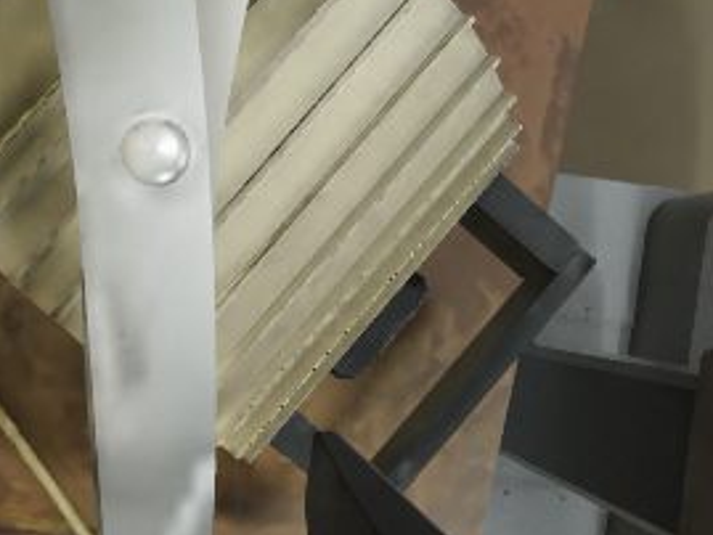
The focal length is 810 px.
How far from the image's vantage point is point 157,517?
4.53 inches

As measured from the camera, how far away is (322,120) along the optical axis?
18.6 centimetres

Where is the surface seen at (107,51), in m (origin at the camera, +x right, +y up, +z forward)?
(-0.037, 0.031, 0.117)

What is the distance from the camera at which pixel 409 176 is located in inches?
8.02

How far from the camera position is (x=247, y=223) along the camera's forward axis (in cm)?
18.3

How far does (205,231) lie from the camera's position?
4.69 inches

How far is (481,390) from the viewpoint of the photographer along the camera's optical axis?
23.1 cm

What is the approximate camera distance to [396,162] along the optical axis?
198mm

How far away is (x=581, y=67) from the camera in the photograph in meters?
1.211

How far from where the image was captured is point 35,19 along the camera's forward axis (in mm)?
189
